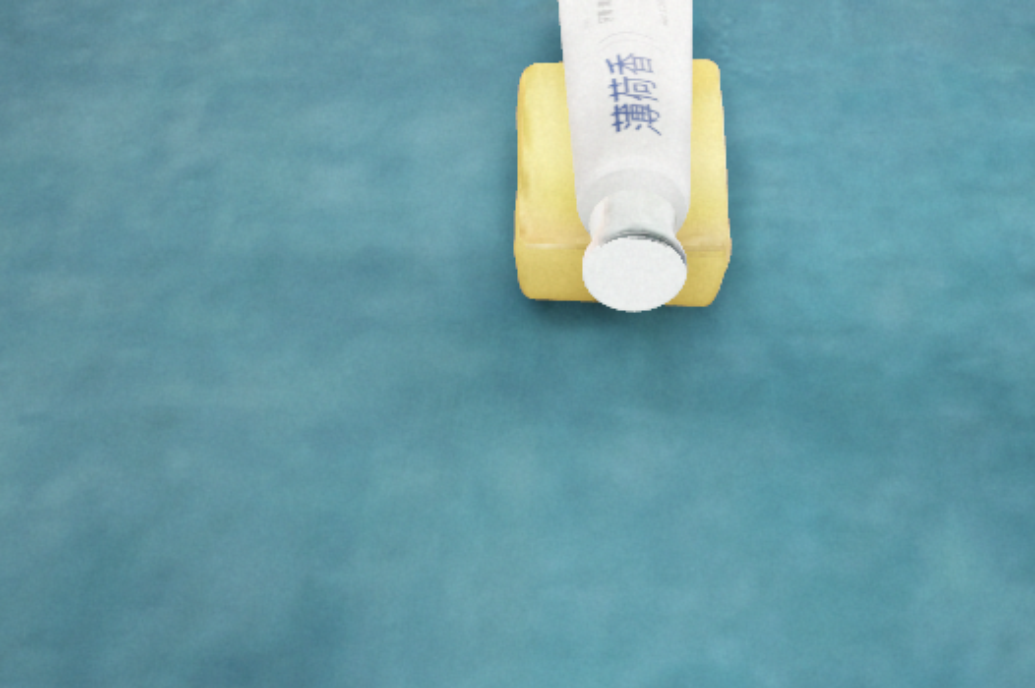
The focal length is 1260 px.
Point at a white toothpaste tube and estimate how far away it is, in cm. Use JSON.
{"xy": [605, 79], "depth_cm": 39.9}
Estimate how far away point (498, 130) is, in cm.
46.1
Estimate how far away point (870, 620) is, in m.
0.34
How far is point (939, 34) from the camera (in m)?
0.50
